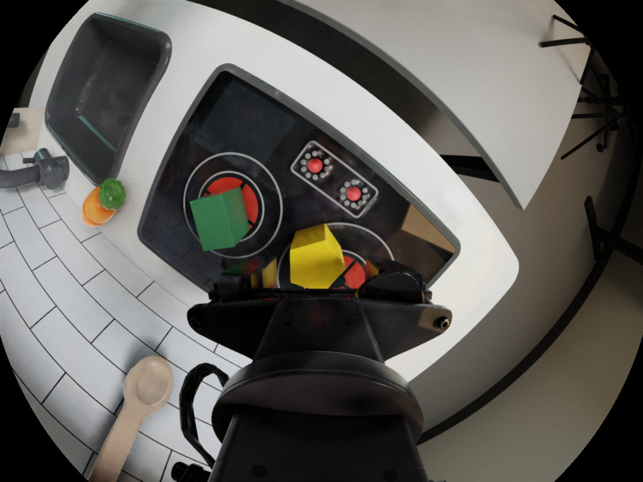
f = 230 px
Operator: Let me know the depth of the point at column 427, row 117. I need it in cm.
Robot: 63.5
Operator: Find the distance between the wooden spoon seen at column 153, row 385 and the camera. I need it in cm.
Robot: 11.4
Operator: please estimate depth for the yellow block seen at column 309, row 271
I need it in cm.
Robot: 15.4
